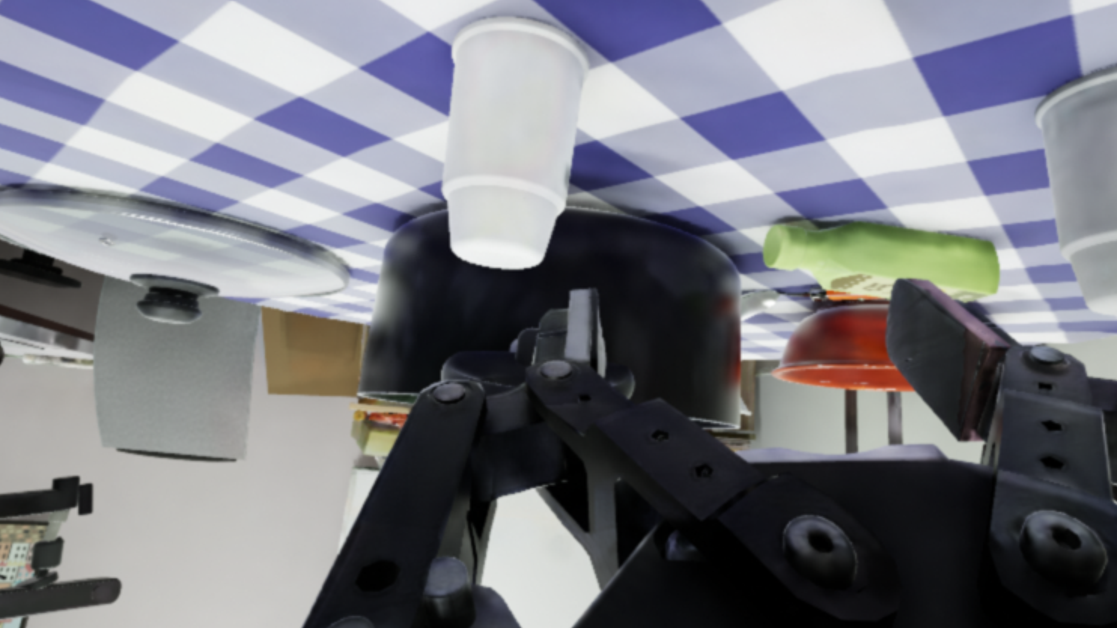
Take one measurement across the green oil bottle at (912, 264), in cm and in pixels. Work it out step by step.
True size ~ 12.4 cm
Opposite edges: (763, 244), (999, 277)
Size in the image = sqrt((999 - 763)**2 + (277 - 244)**2) = 238 px
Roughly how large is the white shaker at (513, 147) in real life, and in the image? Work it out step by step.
True size ~ 7.6 cm
Opposite edges: (504, 267), (523, 18)
Size in the image = sqrt((523 - 504)**2 + (267 - 18)**2) = 250 px
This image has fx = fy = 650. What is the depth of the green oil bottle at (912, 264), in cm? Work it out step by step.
Distance = focal length * true size / size in the image = 650 * 12.4 / 238 = 33.9 cm
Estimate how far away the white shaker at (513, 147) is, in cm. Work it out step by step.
Distance = focal length * true size / size in the image = 650 * 7.6 / 250 = 19.8 cm
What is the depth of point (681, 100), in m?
0.24
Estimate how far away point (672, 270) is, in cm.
34.8
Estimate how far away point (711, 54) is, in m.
0.21
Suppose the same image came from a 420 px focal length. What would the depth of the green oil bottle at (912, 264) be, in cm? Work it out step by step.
Distance = focal length * true size / size in the image = 420 * 12.4 / 238 = 21.9 cm
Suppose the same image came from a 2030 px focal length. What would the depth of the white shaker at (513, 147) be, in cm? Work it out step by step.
Distance = focal length * true size / size in the image = 2030 * 7.6 / 250 = 61.7 cm
